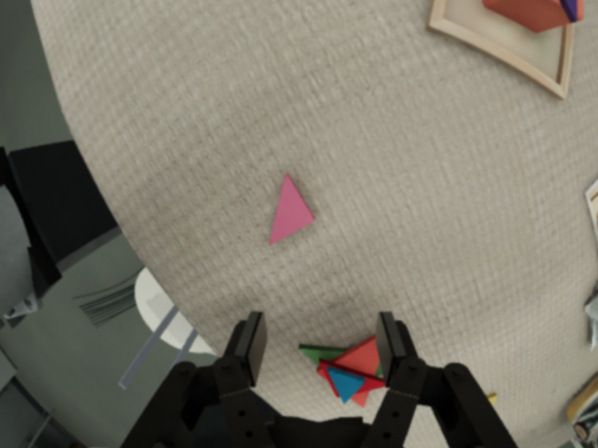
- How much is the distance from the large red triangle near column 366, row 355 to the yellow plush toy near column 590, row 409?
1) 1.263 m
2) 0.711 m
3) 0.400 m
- 3
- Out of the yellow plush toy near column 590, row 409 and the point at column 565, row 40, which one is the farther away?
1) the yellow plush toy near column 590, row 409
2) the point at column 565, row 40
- 1
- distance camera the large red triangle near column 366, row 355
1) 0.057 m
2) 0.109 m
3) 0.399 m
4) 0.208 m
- 4
